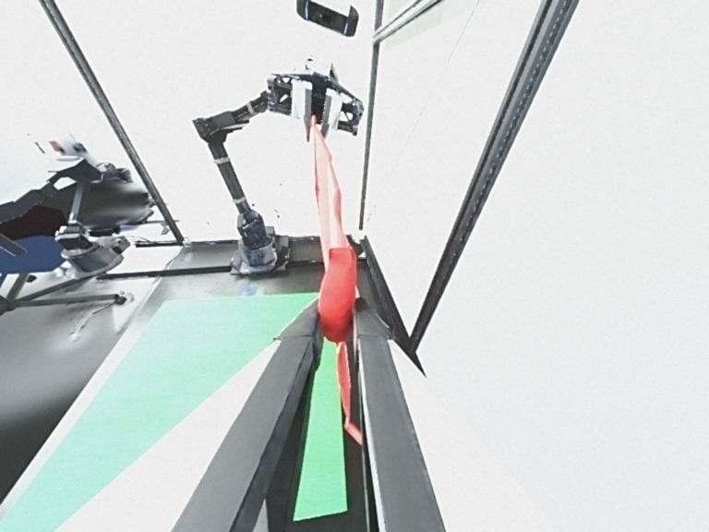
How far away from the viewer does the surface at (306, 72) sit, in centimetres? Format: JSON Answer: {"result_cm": 32.3}
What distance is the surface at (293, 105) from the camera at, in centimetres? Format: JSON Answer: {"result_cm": 32.1}
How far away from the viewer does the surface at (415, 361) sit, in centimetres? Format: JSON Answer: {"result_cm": 54.6}
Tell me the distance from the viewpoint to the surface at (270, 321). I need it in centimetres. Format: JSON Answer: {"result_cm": 53.5}
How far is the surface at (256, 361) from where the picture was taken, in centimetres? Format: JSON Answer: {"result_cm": 5.7}
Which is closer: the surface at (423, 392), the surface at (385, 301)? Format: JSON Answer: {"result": "surface at (423, 392)"}
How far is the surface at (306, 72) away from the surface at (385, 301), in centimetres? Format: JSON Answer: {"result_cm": 57.0}
